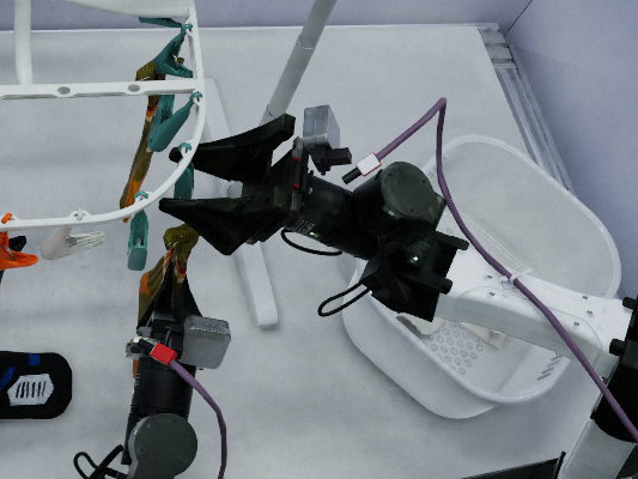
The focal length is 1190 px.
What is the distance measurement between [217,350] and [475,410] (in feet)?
1.627

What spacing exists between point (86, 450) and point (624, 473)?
0.721 metres

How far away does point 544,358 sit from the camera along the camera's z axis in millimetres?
1516

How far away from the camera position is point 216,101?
162.0 centimetres

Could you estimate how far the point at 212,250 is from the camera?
152.5cm

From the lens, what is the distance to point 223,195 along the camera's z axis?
1.540 m

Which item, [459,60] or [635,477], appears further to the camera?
[459,60]

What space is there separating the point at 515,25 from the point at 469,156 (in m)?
0.433

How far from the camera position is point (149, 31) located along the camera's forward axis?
5.443ft

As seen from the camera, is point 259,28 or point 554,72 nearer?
point 259,28

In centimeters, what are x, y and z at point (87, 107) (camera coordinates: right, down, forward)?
(-30.2, -17.3, 156.4)

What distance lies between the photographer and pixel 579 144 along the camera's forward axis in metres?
1.822

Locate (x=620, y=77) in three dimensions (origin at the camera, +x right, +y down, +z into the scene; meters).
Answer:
(0.438, -0.236, 1.727)

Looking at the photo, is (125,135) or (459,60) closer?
(125,135)

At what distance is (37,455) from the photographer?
1.321 m

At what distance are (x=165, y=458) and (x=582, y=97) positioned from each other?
1.007m

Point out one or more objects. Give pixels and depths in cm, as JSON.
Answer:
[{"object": "black sock", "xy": [19, 377], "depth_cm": 132.6}, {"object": "hanger stand", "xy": [290, 72], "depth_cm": 131.3}, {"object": "white clip hanger", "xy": [169, 125], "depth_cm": 112.2}]

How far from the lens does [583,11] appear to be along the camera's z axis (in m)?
1.787
